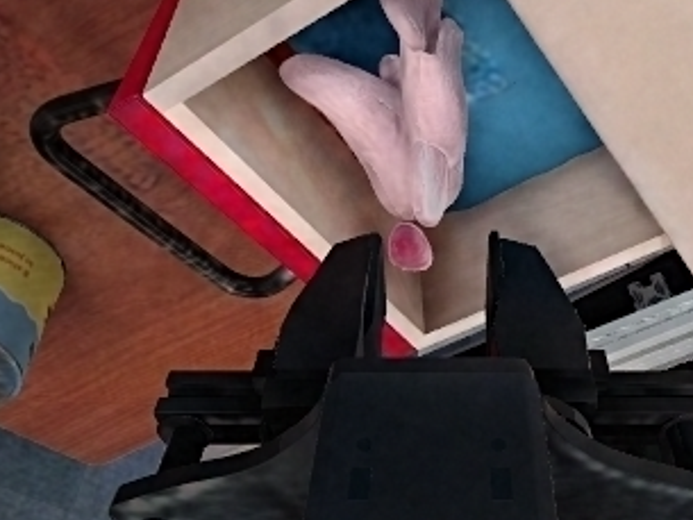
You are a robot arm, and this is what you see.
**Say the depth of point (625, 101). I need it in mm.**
Approximately 127 millimeters.

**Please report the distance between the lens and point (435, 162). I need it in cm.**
It's 17.6 centimeters away.

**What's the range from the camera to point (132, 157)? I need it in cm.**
Its depth is about 27.2 centimeters.

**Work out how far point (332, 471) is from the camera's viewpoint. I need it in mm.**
It's roughly 84 millimeters from the lens.

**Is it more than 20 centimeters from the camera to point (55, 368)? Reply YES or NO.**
YES.

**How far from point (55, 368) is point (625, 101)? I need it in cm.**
Estimated: 32.3 centimeters.

